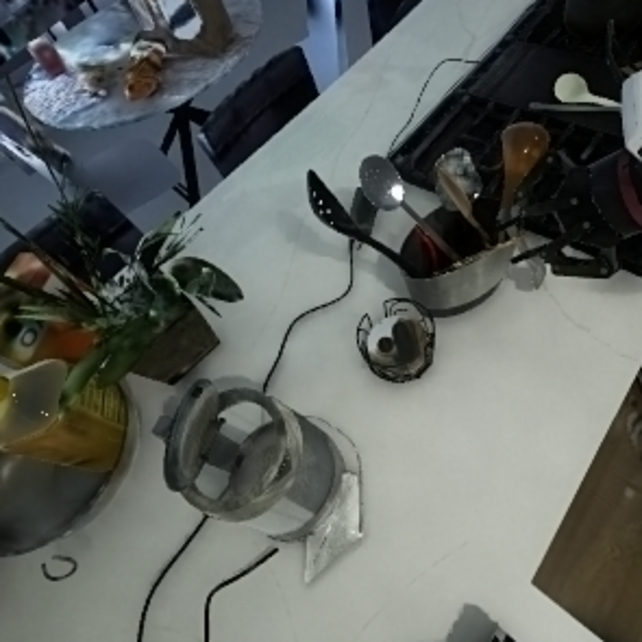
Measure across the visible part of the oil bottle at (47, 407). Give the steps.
Real size: about 14.1 cm
Edge pixels: (36, 459), (58, 359)
Size in the image = sqrt((58 - 36)^2 + (459 - 359)^2) = 102 px
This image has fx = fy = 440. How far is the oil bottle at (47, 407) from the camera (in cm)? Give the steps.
Distance from the camera = focal length * real size / size in the image = 440 * 14.1 / 102 = 60.8 cm
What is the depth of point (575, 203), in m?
0.42
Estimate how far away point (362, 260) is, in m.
0.85
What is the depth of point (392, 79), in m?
1.14
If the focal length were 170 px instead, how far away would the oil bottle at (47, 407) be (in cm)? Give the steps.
Distance from the camera = focal length * real size / size in the image = 170 * 14.1 / 102 = 23.5 cm
